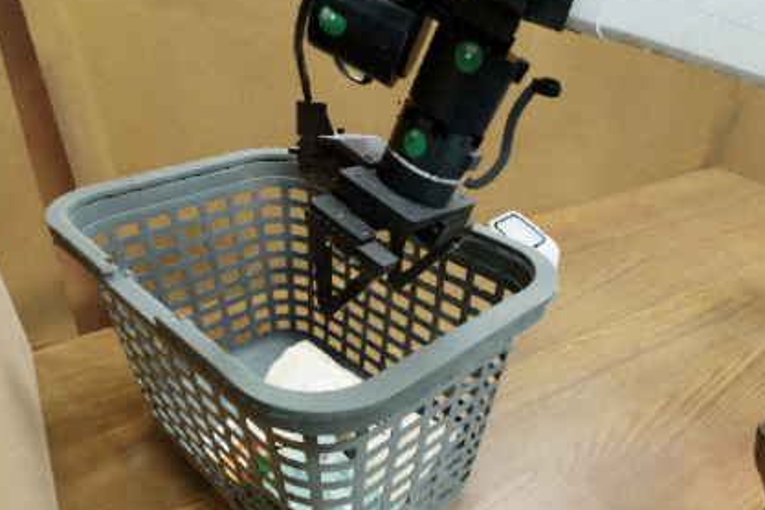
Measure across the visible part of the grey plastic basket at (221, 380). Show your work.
Physical size ≈ 45.3 cm
Edge pixels: (188, 163), (471, 470)
Size in the image = √((471 − 188)² + (470 − 163)²) = 418 px
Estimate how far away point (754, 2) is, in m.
0.32
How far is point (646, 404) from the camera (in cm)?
81.2
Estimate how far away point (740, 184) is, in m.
1.50
